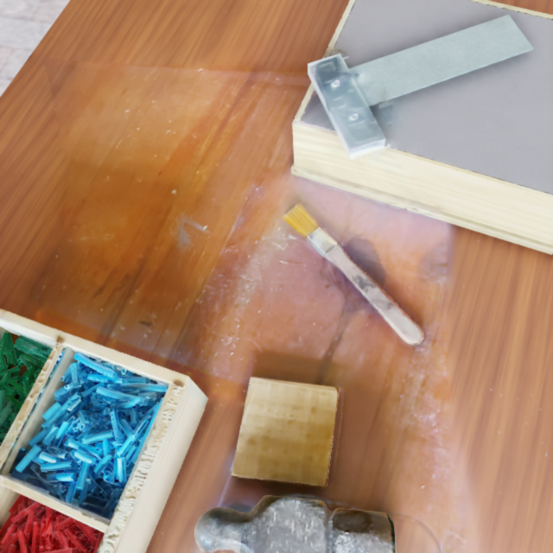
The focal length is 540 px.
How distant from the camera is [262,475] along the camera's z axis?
1.047 feet

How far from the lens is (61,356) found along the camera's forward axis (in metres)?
0.298

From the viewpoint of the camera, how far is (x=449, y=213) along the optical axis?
0.380 metres

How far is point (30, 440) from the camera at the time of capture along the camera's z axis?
28.4cm

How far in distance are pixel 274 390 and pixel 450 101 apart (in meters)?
0.222

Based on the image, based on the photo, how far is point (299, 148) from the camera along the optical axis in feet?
1.250

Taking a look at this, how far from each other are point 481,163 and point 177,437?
0.807ft

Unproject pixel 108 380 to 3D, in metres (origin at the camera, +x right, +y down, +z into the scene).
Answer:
(-0.092, 0.057, 0.298)

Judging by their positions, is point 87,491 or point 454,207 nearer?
point 87,491

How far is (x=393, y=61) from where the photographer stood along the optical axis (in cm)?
36.7

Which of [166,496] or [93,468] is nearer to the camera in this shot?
[93,468]

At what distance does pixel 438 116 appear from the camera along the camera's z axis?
1.163 feet

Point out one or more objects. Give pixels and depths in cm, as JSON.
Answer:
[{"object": "paintbrush", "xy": [377, 295], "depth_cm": 36.1}, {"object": "small wood block", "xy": [274, 445], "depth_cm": 32.5}, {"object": "blue cylinder", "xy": [142, 399], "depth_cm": 28.7}, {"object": "large wooden box", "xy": [389, 167], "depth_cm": 36.0}]

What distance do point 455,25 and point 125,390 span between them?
332 millimetres

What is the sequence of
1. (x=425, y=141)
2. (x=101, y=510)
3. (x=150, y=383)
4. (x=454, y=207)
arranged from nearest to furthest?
(x=101, y=510) → (x=150, y=383) → (x=425, y=141) → (x=454, y=207)

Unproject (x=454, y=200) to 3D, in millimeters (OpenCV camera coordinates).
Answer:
(120, -51, 365)

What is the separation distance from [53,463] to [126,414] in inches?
1.75

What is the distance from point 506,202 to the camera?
345 mm
